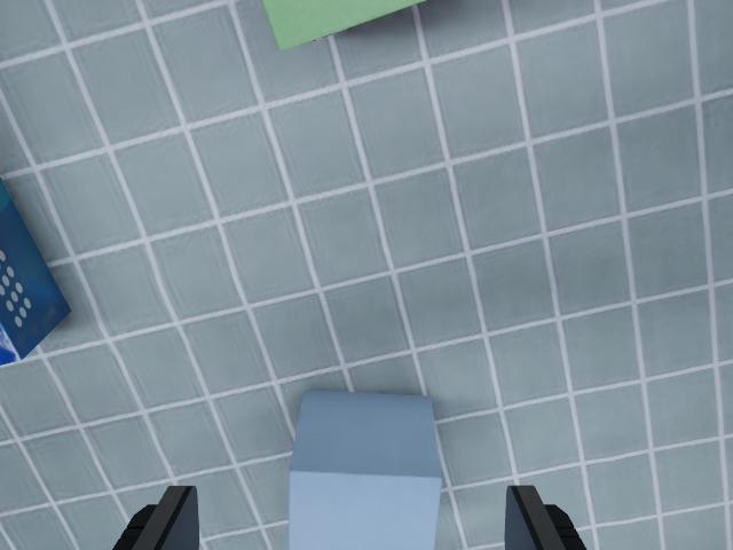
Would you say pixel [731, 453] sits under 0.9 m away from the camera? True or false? True
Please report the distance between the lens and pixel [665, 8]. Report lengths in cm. Roughly 29.3 cm.
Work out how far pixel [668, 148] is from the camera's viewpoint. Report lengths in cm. Estimated at 31.5 cm.
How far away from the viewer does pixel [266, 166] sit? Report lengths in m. About 0.323 m.
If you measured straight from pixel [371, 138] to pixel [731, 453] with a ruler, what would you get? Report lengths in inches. Approximately 10.7 in.
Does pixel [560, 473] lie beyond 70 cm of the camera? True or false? False
